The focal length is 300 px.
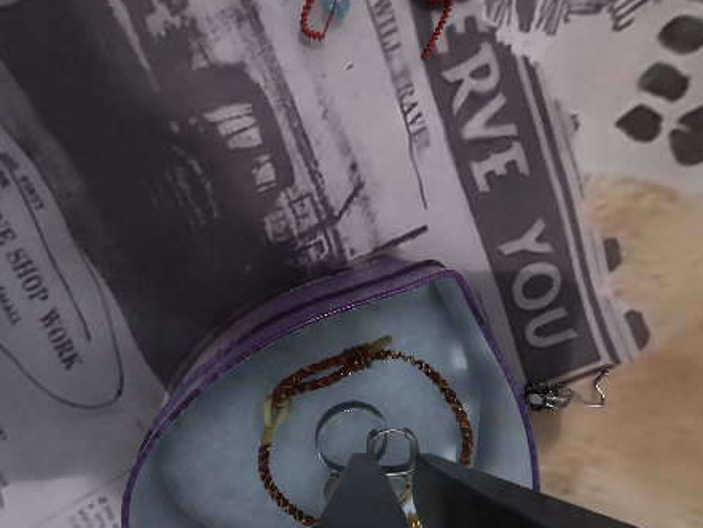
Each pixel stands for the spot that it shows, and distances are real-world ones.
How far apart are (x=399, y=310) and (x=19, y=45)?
0.389 ft

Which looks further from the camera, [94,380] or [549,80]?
[549,80]

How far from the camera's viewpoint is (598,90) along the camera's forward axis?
103 mm

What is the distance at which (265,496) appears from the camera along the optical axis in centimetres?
8.4

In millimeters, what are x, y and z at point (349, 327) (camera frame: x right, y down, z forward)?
(-2, 18, 85)

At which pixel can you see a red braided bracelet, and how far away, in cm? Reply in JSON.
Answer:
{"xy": [278, 396], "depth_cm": 7.4}

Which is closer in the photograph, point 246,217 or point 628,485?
point 246,217

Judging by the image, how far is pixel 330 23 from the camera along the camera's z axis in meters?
0.085

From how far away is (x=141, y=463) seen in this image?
0.191 feet

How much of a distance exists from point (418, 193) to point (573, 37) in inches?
2.36

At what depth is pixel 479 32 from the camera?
0.319 feet

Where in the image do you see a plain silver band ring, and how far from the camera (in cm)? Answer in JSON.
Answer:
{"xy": [365, 407], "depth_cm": 8.5}

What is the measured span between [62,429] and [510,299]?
0.154m

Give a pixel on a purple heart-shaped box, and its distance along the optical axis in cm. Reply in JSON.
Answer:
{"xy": [318, 300], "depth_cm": 7.4}

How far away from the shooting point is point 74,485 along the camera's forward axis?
0.083 metres

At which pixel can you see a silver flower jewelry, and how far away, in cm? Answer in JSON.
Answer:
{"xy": [536, 394], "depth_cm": 11.8}

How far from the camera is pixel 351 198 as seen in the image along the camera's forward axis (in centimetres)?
9.6

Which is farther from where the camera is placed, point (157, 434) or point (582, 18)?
point (582, 18)

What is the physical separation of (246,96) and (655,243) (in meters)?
0.134

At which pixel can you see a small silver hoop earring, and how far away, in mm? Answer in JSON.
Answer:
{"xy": [415, 450], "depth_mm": 65}

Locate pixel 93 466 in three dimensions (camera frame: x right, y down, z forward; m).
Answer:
(-0.086, 0.067, 0.085)

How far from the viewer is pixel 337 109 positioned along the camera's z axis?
0.090 meters
